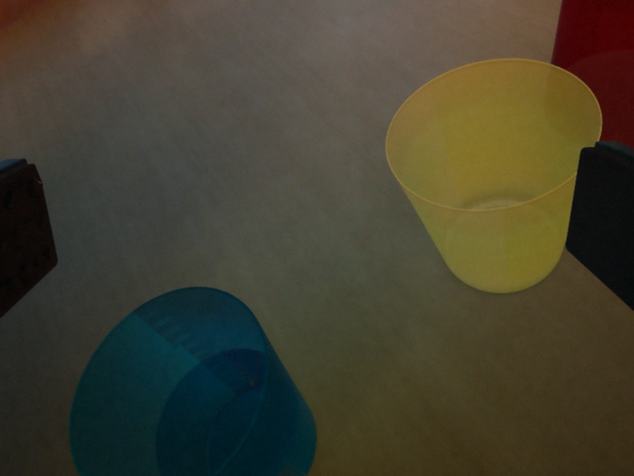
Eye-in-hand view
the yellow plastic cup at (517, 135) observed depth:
10 inches
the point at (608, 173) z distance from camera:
3 inches
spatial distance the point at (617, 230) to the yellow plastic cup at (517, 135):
7 inches
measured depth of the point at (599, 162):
3 inches
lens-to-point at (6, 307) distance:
3 inches
